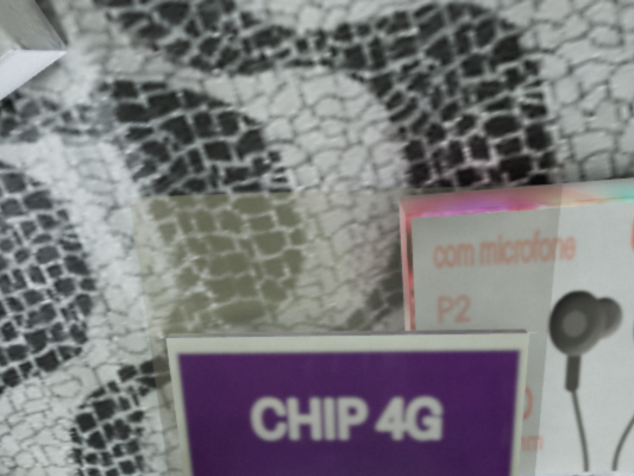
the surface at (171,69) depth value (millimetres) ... 144
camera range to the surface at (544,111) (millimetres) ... 142
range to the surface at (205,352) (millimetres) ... 88
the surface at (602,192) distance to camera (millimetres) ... 132
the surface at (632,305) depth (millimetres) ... 133
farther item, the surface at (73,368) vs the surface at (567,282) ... surface at (73,368)
